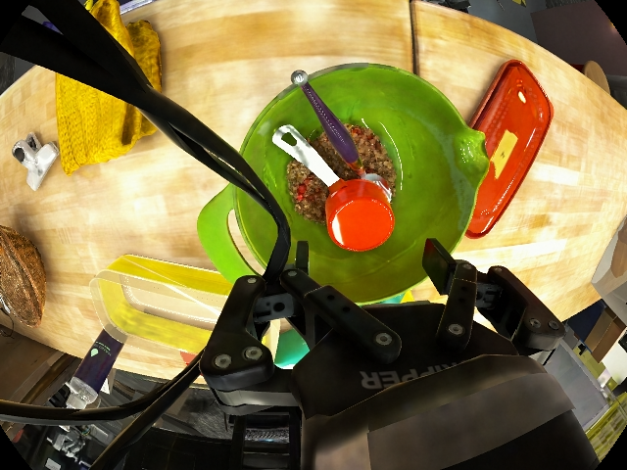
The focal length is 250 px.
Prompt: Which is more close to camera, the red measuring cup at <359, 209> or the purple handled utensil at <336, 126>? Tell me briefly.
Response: Should be the purple handled utensil.

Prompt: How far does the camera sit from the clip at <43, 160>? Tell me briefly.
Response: 18.6 centimeters or so.

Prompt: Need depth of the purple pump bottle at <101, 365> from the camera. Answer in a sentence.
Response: It's about 24.6 centimeters away.

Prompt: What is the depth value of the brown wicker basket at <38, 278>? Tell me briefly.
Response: Approximately 23.1 centimeters.

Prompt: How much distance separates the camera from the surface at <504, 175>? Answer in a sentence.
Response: Its depth is about 24.2 centimeters.

